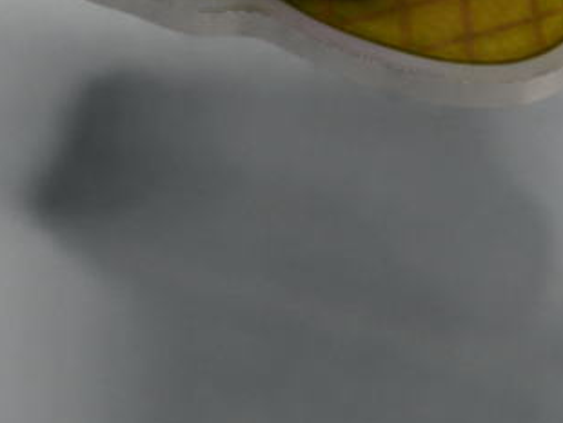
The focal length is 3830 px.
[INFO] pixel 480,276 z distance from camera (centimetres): 45
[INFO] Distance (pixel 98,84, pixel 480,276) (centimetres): 5
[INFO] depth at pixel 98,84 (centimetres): 47
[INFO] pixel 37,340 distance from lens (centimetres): 43
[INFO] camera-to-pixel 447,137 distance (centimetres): 47
